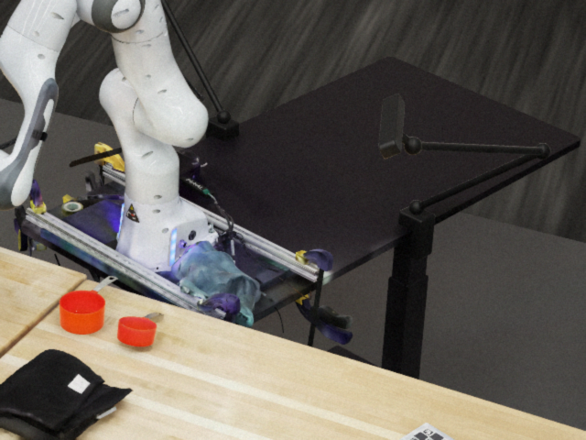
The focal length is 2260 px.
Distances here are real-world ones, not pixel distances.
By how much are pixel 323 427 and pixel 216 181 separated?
102.2cm

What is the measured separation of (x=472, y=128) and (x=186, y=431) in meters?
1.47

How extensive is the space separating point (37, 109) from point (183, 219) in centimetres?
54.8

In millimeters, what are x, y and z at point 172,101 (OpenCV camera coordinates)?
(-234, -230, 4380)

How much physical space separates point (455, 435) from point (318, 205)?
0.94 meters

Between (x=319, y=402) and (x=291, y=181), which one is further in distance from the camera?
(x=291, y=181)

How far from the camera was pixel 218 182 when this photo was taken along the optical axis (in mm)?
4957

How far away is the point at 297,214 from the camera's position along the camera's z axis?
190.90 inches

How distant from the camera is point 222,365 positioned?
423.5 centimetres

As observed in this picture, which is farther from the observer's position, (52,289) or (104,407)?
(52,289)

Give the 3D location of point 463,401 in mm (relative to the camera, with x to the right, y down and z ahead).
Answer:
(316, 337, 4178)

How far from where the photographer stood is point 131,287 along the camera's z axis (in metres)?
4.56

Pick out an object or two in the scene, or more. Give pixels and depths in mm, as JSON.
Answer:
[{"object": "red measuring cup", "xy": [86, 313], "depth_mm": 4359}, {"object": "black folded cloth", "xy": [79, 400], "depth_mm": 4043}]

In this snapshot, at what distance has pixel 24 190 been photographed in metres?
4.17

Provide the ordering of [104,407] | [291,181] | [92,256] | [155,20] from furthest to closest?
[291,181], [92,256], [155,20], [104,407]

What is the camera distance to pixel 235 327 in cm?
435.0

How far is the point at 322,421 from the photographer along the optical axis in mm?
4097

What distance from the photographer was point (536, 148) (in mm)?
4531
